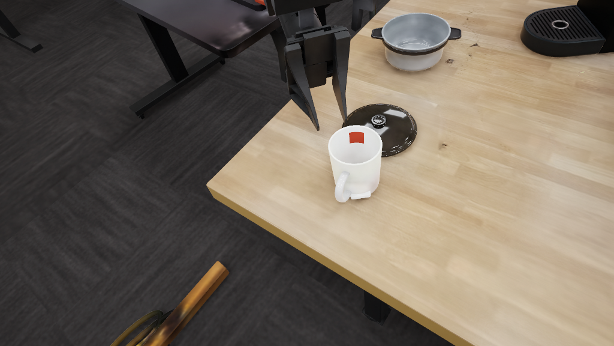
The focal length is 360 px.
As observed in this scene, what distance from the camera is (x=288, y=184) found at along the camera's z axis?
0.570 meters

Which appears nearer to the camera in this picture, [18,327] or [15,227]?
[18,327]

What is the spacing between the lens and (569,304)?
407 millimetres

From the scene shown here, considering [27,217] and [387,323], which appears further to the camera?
[27,217]

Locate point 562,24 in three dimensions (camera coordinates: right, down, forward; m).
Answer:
(0.472, -0.275, 0.673)

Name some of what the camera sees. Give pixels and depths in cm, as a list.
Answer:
- white cup (364,146): 53.7 cm
- pot (401,33): 74.0 cm

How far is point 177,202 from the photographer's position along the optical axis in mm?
1497

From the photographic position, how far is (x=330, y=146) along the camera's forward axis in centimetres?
49.8

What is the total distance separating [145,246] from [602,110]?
1.403 m

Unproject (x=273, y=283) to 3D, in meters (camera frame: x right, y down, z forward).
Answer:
(-0.114, 0.369, 1.222)

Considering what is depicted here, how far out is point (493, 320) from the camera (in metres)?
0.409

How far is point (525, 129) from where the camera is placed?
0.570 metres

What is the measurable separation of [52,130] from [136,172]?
2.243 feet

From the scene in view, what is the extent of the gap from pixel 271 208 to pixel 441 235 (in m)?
0.242

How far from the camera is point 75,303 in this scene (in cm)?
128.0

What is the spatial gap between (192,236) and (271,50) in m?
1.207

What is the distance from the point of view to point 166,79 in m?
2.062

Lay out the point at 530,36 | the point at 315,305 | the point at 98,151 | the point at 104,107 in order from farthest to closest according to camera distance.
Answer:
the point at 104,107 > the point at 98,151 > the point at 315,305 > the point at 530,36
